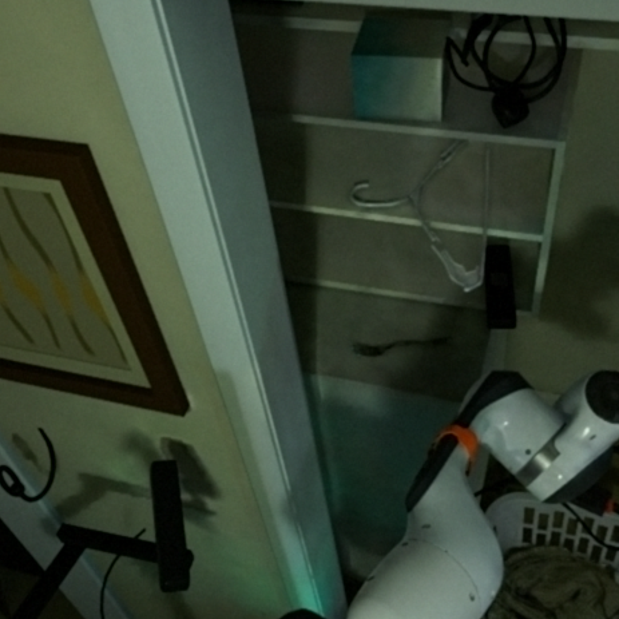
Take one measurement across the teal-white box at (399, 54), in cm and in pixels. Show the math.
Real size ≈ 14.8 cm
Opposite edges: (398, 120), (401, 18)
Size in the image = √((401 - 398)² + (120 - 18)²) = 102 px
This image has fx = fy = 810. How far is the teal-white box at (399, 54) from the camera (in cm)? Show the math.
Depth = focal length × real size / size in the image = 810 × 14.8 / 102 = 117.5 cm
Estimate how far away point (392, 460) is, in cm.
153.9
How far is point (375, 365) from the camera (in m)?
1.40
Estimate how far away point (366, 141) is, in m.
1.50
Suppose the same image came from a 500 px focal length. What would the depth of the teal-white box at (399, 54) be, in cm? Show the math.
Depth = focal length × real size / size in the image = 500 × 14.8 / 102 = 72.5 cm
